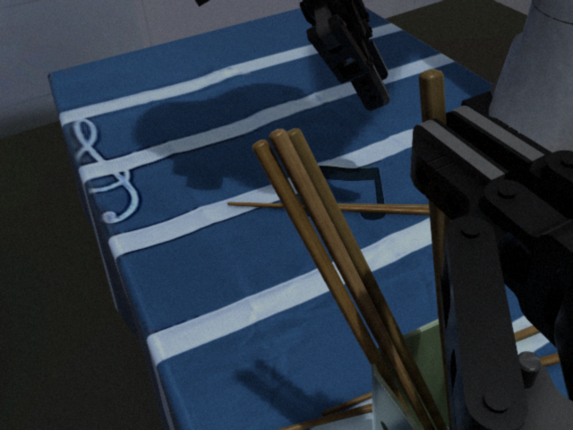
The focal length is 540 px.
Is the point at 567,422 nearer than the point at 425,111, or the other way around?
the point at 567,422

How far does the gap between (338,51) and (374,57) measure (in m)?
0.096

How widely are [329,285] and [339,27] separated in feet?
0.671

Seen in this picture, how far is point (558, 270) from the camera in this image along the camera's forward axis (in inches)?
5.36

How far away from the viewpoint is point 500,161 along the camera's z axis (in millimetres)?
172

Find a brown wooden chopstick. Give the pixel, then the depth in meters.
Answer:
(300, 176), 0.230 meters

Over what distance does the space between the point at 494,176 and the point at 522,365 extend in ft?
0.206

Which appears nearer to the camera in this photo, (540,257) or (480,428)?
(480,428)

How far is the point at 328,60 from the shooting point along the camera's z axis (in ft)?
1.318

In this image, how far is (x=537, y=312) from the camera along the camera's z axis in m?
0.149

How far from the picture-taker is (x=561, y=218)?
143mm

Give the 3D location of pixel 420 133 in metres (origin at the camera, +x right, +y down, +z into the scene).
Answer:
(0.045, -0.027, 0.183)

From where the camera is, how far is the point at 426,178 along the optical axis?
0.181 meters

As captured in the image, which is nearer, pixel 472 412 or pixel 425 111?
pixel 472 412

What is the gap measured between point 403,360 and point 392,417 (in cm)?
2.8

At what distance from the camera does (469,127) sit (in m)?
0.178

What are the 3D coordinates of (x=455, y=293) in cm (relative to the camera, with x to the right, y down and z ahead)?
(4.0, 1.9, 13.0)

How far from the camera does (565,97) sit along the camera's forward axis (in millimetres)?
554
